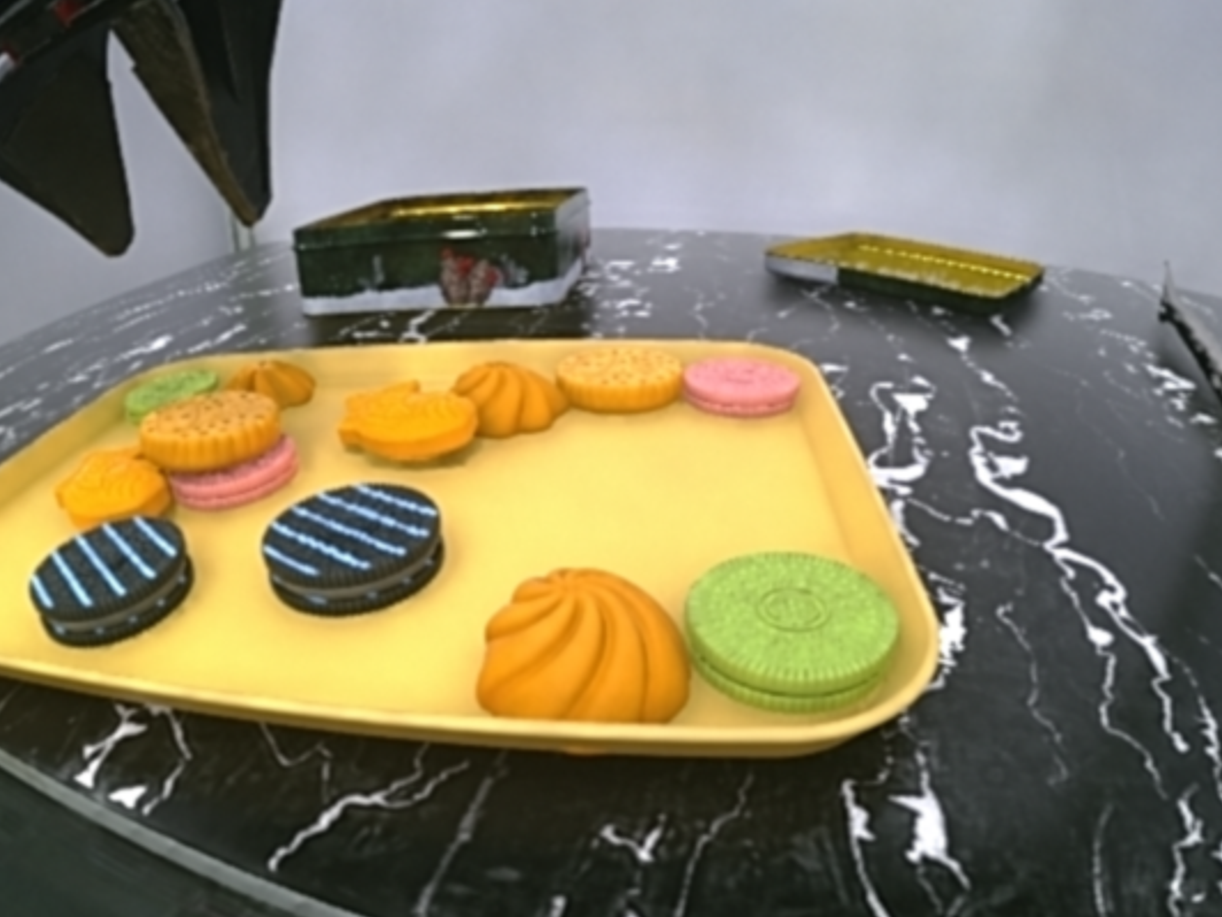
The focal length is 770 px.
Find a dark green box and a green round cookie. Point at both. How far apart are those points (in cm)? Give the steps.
Dark green box: at (336, 274), depth ≈ 43.9 cm
Green round cookie: at (795, 658), depth ≈ 14.2 cm
Difference across the image ≈ 26.3 cm
Depth difference = 43.9 − 14.2 = 29.7 cm
Distance = √(difference across the image² + depth difference²) = √(26.3² + 29.7²) = 39.7 cm
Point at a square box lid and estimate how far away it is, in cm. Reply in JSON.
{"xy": [963, 283], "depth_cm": 50.8}
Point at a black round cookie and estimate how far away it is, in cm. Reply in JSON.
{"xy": [136, 568], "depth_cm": 17.0}
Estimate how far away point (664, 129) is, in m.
0.718
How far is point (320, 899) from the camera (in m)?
0.110
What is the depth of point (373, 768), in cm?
13.7
